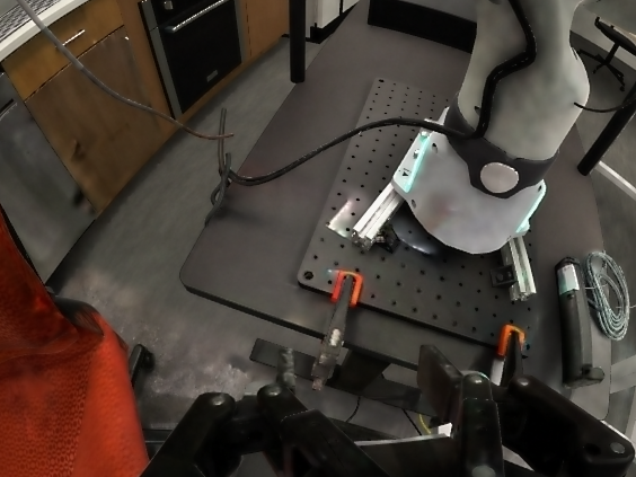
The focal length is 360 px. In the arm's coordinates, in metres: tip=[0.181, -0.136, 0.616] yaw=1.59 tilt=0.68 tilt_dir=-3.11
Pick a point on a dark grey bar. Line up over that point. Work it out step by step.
Dark grey bar: pixel (582, 374)
Going straight down, the gripper lands at: (311, 425)
Gap right in the image ≈ 0.309 m
Gap up in the image ≈ 0.001 m
Image right, in the arm's axes = (cos(yaw), sin(yaw)) = (cos(1.59), sin(1.59)) = (-0.019, 1.000)
Image up, in the arm's axes = (-sin(yaw), cos(yaw)) = (-1.000, -0.019)
Move = gap right · image right + gap up · image up = 0.309 · (-0.019, 1.000) + 0.001 · (-1.000, -0.019) = (-0.007, 0.309) m
New position = tip + move = (0.181, -0.136) + (-0.007, 0.309) = (0.174, 0.173) m
Length of the move = √((-0.007)² + 0.309²) = 0.309 m
Lined up before the move (within 0.02 m)? 0.309 ≥ 0.02, so no
